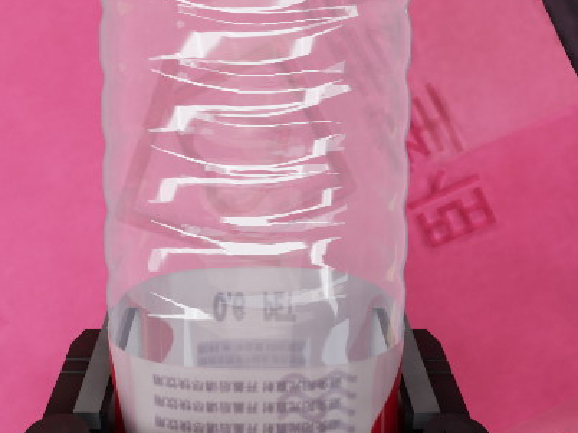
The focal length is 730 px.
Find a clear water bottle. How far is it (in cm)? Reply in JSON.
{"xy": [217, 6], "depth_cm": 12.2}
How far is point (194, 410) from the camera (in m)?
0.130
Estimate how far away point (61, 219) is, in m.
0.239
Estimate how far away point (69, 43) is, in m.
0.233
